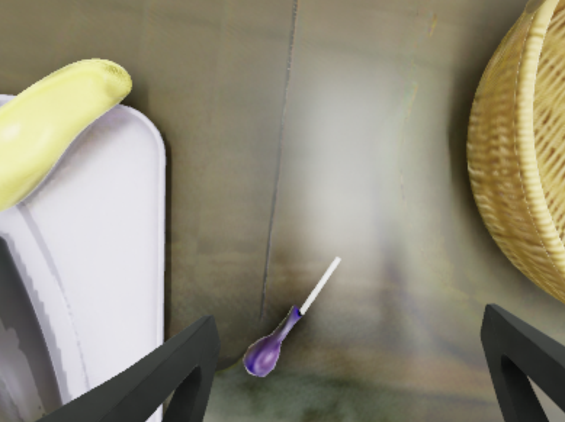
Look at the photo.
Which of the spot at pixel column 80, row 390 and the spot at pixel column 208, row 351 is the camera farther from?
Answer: The spot at pixel column 80, row 390
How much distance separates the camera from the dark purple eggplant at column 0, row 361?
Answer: 22.3 cm
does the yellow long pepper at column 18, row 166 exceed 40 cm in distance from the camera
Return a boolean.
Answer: False
